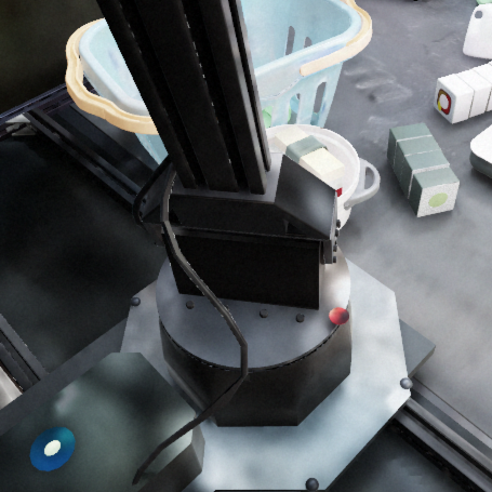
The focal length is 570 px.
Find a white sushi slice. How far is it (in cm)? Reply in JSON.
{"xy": [475, 109], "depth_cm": 62.5}
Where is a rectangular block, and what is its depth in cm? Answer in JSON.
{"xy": [411, 129], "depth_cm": 56.4}
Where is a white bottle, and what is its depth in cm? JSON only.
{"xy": [489, 38], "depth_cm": 69.4}
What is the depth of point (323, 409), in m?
0.378
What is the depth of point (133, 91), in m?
0.602
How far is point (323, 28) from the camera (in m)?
0.584
